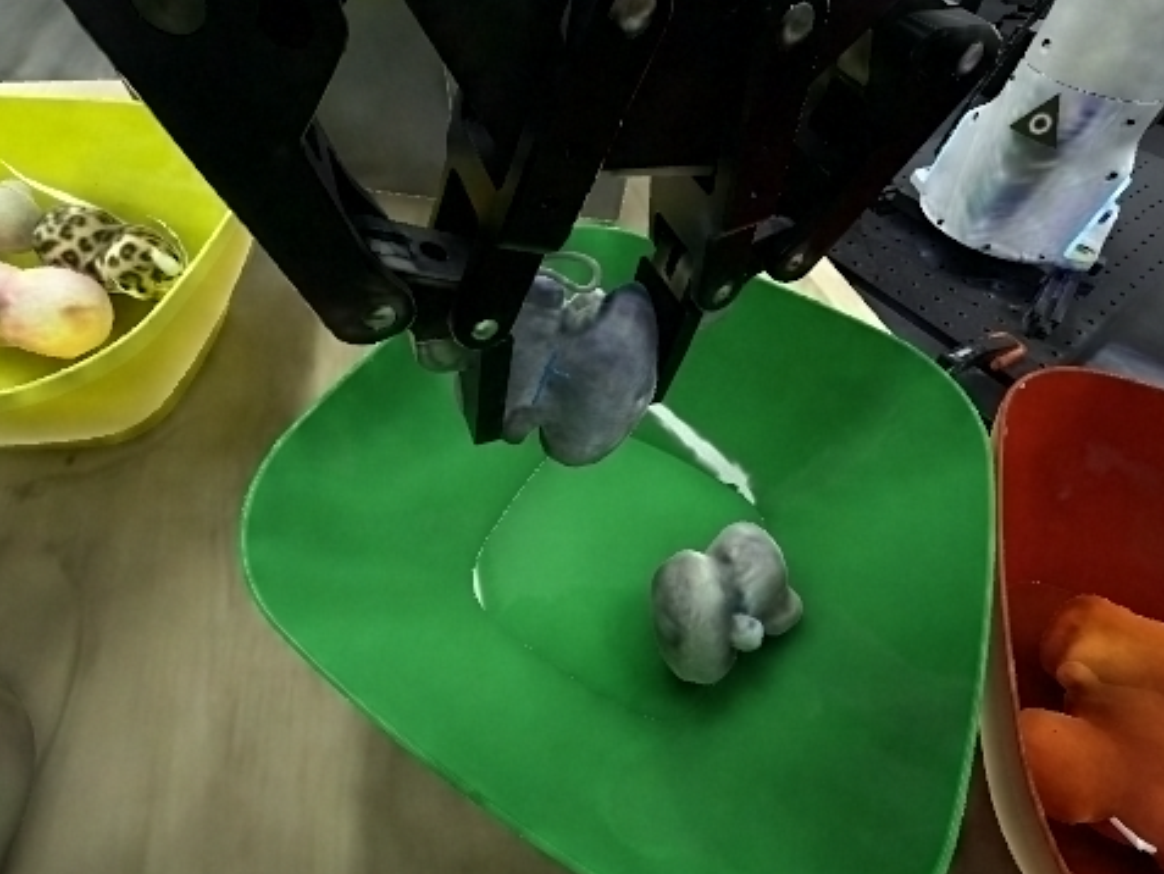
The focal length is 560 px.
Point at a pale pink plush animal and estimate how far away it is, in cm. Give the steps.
Location: (69, 328)
Opposite edges: (15, 346), (27, 269)
Span in pixels = √((27 − 15)² + (346 − 269)²) = 78 px
Physical span ≈ 3.5 cm
Distance from the camera = focal length × physical span ÷ span in pixels = 560 × 3.5 ÷ 78 = 25.1 cm
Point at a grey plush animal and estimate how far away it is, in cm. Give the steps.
Location: (743, 611)
Opposite edges: (656, 639), (786, 568)
Span in pixels = √((786 − 656)² + (639 − 568)²) = 148 px
Physical span ≈ 5.2 cm
Distance from the camera = focal length × physical span ÷ span in pixels = 560 × 5.2 ÷ 148 = 19.7 cm
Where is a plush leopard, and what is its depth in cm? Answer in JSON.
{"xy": [96, 245], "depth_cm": 27.2}
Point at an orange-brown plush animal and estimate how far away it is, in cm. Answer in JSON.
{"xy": [1082, 767], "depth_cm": 17.4}
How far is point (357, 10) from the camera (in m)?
0.301
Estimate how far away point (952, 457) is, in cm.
19.7
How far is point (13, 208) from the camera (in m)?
0.263
